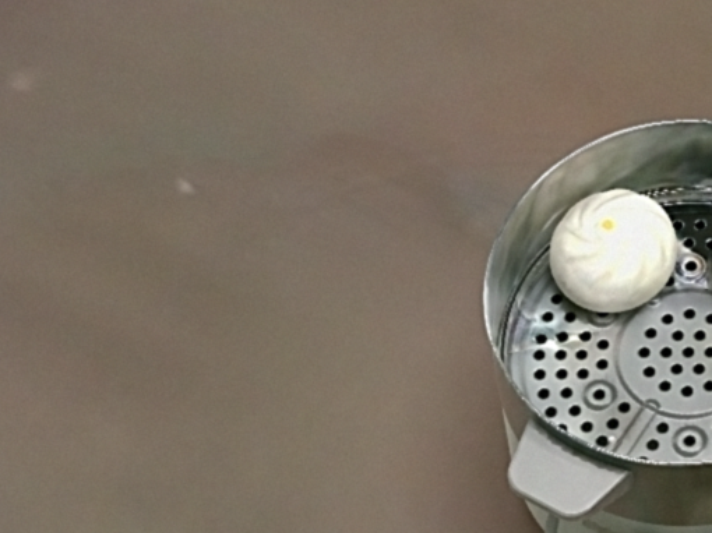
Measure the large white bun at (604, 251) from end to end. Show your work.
True span ≈ 7.9 cm
Endpoints: (550, 251), (676, 251)
Span in the image = 676 - 550 = 126 px
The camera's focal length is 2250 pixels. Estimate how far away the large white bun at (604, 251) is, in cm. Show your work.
Distance from the camera = focal length × true span / span in the image = 2250 × 7.9 / 126 = 141.1 cm
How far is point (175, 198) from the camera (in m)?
1.639
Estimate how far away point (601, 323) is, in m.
1.412
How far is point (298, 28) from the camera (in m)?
1.704
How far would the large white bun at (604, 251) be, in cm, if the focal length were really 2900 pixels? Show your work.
Distance from the camera = focal length × true span / span in the image = 2900 × 7.9 / 126 = 181.8 cm
